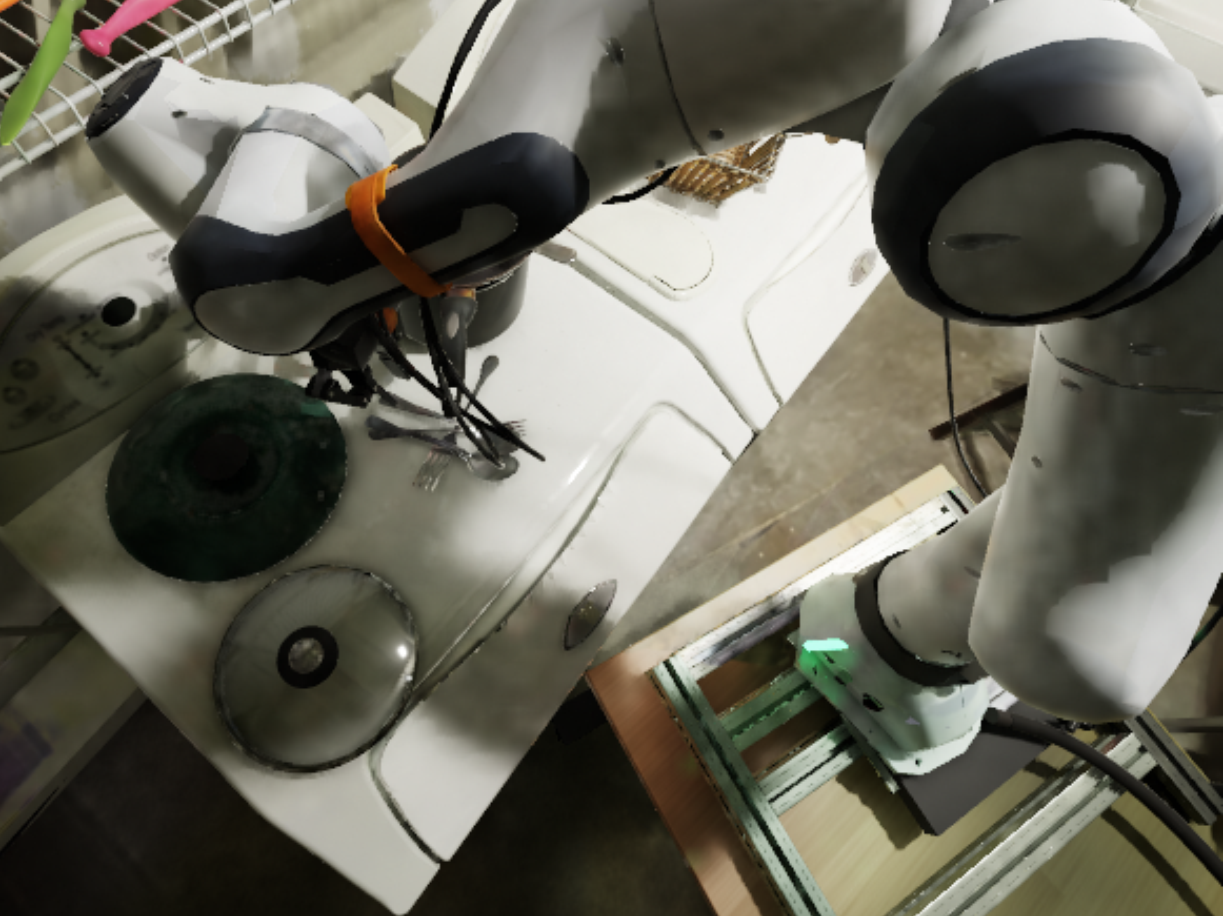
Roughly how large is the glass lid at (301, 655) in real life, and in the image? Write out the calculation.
Actual size ~ 18.6 cm
Opposite edges: (248, 602), (383, 736)
Size in pixels = sqrt((383 - 248)**2 + (736 - 602)**2) = 190 px
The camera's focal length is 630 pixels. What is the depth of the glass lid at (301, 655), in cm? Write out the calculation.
Distance = focal length * actual size / size in pixels = 630 * 18.6 / 190 = 61.7 cm
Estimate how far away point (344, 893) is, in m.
1.28
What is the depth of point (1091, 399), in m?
0.33
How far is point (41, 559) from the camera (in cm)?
63.1
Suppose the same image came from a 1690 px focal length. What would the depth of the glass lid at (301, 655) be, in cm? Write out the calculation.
Distance = focal length * actual size / size in pixels = 1690 * 18.6 / 190 = 165.4 cm
